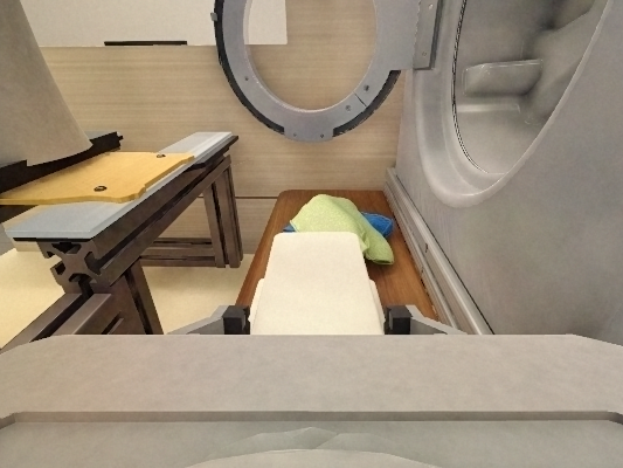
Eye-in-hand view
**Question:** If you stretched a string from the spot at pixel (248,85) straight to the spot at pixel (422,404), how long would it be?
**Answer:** Taking depth into account, the spot at pixel (248,85) and the spot at pixel (422,404) are 43.9 cm apart.

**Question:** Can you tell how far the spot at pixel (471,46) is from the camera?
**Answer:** The estimated depth of the spot at pixel (471,46) from the camera is 32.7 cm.

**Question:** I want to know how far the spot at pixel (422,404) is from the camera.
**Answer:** From where the picture was taken, the spot at pixel (422,404) is about 7.5 cm away.

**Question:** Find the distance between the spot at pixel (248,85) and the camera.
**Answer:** The distance from the camera to the spot at pixel (248,85) is 42.5 cm.

